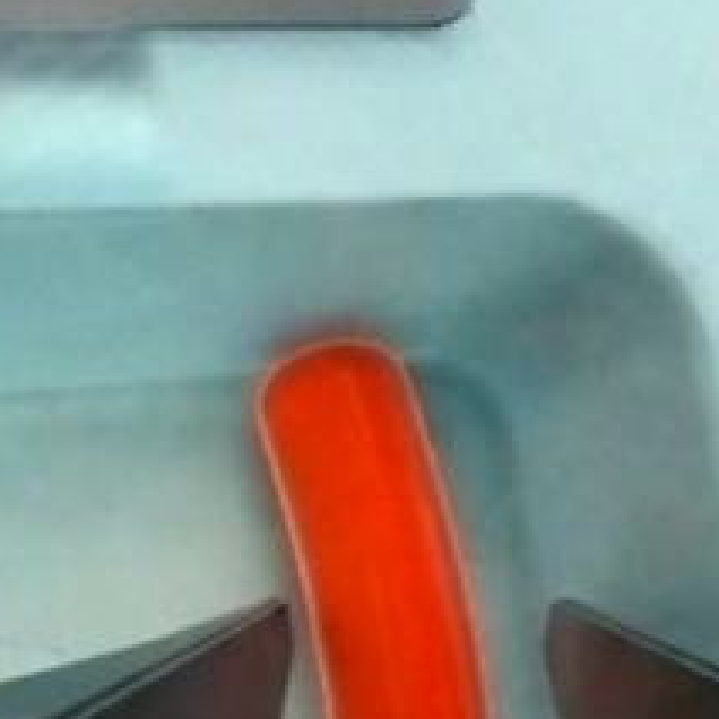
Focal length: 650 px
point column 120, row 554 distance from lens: 12 centimeters
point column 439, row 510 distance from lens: 10 centimeters
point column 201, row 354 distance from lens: 11 centimeters
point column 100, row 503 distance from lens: 12 centimeters
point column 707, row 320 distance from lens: 8 centimeters
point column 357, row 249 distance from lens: 9 centimeters
